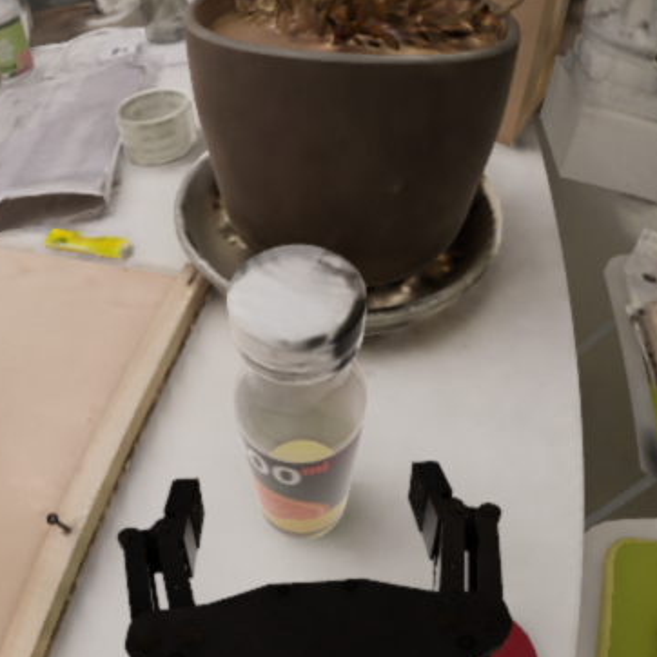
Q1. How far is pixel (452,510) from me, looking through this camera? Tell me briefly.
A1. Judging by eye, pixel (452,510) is 0.142 m from the camera.

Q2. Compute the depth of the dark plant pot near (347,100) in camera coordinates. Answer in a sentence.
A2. From the viewpoint of this photo, the dark plant pot near (347,100) is 0.246 m away.

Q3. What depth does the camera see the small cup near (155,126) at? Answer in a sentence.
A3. Relative to the camera, the small cup near (155,126) sits at a depth of 0.472 m.

